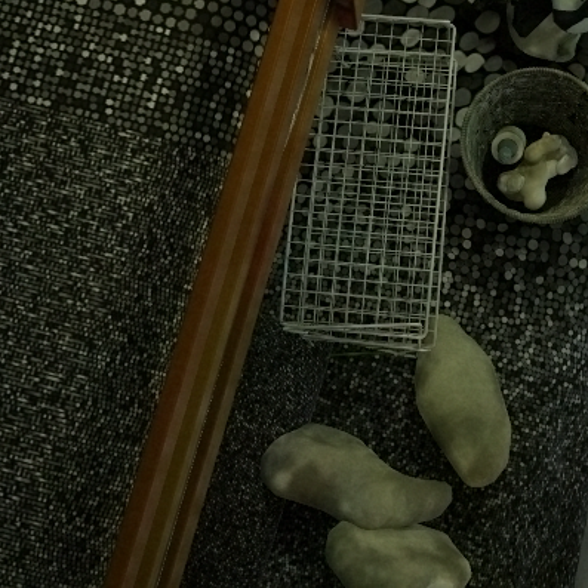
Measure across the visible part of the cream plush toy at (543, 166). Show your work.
Physical size ≈ 15.6 cm
Edges: (511, 199), (568, 142)
Size in pixels = √((568 − 511)² + (199 − 142)²) = 81 px
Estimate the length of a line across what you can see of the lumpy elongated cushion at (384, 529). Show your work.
Physical size ≈ 42.5 cm
Edges: (260, 467), (470, 572)
Size in pixels = √((470 − 260)² + (572 − 467)²) = 235 px
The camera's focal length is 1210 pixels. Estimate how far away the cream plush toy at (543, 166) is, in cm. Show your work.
Depth = focal length × physical size ÷ size in pixels = 1210 × 15.6 ÷ 81 = 233.0 cm
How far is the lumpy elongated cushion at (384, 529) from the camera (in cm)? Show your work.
Depth = focal length × physical size ÷ size in pixels = 1210 × 42.5 ÷ 235 = 218.8 cm
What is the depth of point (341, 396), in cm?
236.6
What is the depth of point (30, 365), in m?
1.468
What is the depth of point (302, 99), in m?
1.704
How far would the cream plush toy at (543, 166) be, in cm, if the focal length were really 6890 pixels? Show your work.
Depth = focal length × physical size ÷ size in pixels = 6890 × 15.6 ÷ 81 = 1327.0 cm
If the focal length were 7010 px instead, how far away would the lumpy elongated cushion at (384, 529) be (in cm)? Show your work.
Depth = focal length × physical size ÷ size in pixels = 7010 × 42.5 ÷ 235 = 1267.8 cm
